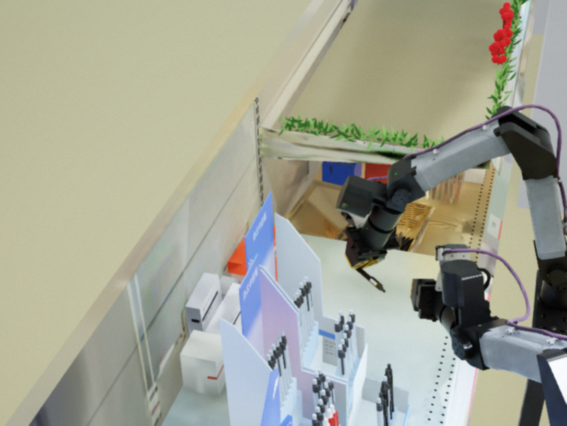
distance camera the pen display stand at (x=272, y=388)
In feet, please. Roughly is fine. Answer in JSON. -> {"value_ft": 4}
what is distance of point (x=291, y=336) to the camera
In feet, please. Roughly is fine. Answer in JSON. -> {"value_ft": 4}
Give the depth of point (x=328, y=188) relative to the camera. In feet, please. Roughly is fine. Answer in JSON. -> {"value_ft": 7}
